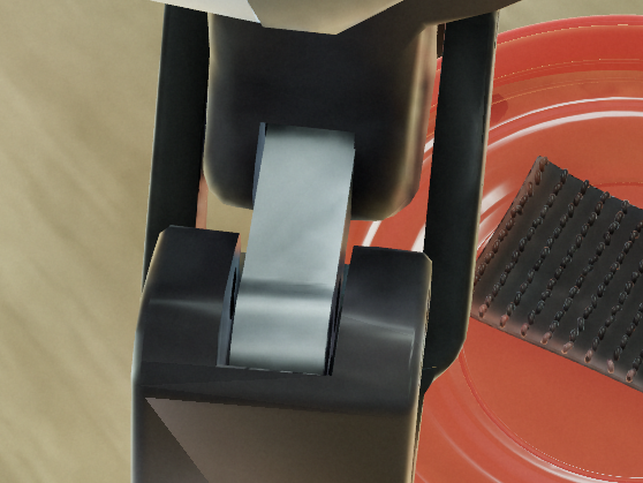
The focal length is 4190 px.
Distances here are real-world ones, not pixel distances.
The vector from the spot at [243, 194] to the spot at [479, 117] has a length of 31 mm.
In camera coordinates, the spot at [479, 117] has a depth of 437 mm.
As far as I can tell, the spot at [161, 223] is 443 mm from the camera.
The direct distance between the spot at [262, 435] and the spot at [161, 223] works out to 46 mm.
The spot at [165, 170] appears at a camera distance of 442 mm.
